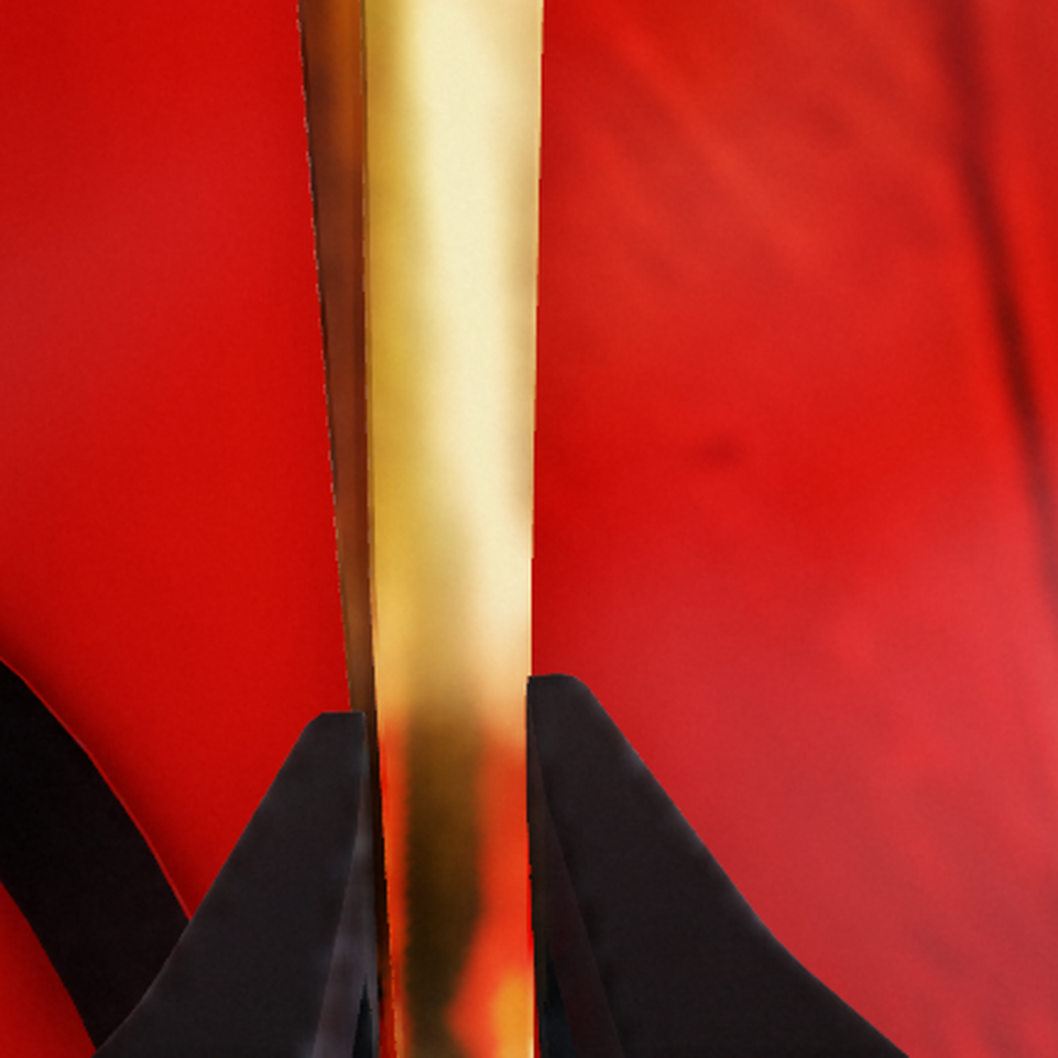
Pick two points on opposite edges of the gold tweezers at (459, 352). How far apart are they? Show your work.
Physical size ~ 1.4 cm
Endpoints: (323, 351), (536, 353)
Apparent size = sqrt((536 - 323)**2 + (353 - 351)**2) = 213 px
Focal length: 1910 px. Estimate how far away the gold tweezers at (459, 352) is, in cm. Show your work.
Distance = focal length * physical size / apparent size = 1910 * 1.4 / 213 = 12.6 cm
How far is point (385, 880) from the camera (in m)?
0.12
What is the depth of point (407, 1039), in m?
0.11
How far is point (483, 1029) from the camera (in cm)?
11.2
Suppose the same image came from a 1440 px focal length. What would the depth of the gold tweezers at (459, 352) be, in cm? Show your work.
Distance = focal length * physical size / apparent size = 1440 * 1.4 / 213 = 9.5 cm
